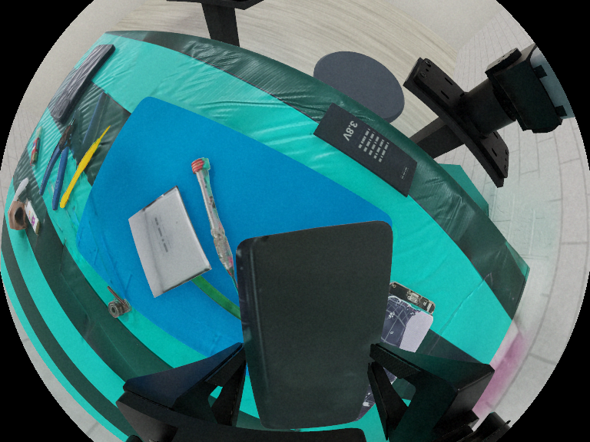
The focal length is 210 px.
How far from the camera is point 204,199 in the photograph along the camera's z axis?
151 millimetres

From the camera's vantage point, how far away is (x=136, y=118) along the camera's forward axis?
0.153 meters

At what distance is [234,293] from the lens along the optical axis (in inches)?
6.08

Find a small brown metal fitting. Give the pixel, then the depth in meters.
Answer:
(116, 309), 0.129 meters

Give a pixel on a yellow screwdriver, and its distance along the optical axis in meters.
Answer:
(82, 165), 0.138 meters

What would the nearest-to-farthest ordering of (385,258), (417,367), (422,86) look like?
(417,367) → (385,258) → (422,86)

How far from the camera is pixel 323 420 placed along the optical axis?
98mm

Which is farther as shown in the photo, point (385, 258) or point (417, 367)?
point (385, 258)

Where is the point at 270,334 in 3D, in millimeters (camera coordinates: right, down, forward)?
(-13, 60, 97)

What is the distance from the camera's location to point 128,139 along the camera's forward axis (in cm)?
15.1

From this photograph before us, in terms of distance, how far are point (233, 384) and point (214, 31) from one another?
1.684 feet

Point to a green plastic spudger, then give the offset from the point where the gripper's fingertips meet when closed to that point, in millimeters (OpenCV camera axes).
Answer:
(220, 297), offset (-66, -22, 39)

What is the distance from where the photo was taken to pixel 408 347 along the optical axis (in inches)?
6.16

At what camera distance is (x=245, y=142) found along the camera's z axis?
0.163 meters

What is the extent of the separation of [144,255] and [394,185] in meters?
0.229

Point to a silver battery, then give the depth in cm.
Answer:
(169, 232), 14.3 cm

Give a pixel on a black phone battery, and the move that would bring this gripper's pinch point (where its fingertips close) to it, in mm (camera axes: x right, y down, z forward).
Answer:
(350, 136), offset (43, -157, 65)

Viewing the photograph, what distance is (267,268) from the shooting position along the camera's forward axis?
0.096m

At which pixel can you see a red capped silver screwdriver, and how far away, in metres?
(219,239), 0.149 metres

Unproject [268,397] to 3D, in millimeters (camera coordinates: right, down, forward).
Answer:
(-17, 115, 98)

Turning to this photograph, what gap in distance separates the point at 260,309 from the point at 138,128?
0.207 m

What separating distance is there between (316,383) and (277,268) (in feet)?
0.258

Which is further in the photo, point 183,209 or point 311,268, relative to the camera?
point 183,209
